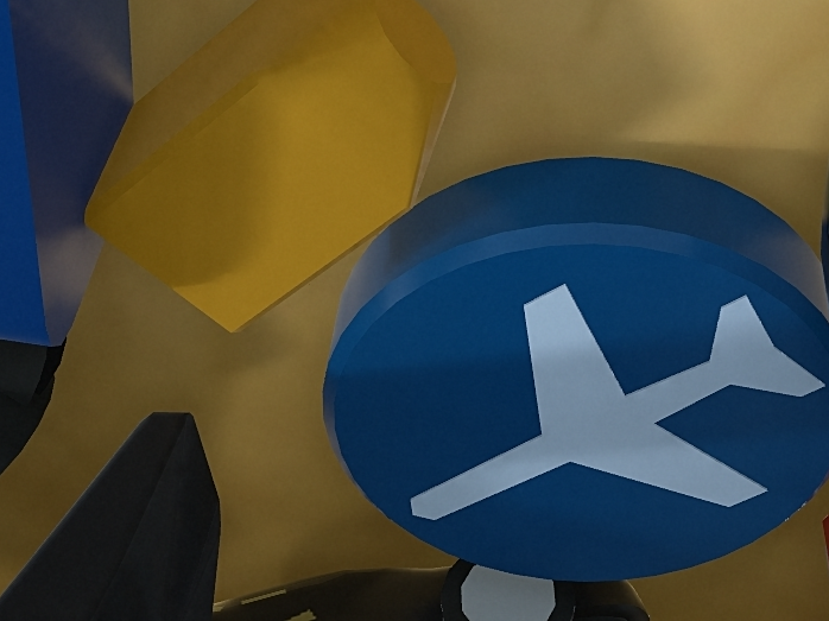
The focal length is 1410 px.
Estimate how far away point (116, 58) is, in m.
0.091
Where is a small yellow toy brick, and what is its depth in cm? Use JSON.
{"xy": [231, 206], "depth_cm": 8.7}
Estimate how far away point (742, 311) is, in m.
0.098
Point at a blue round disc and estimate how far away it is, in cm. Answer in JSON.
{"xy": [621, 343], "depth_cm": 10.0}
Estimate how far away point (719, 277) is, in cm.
9.6
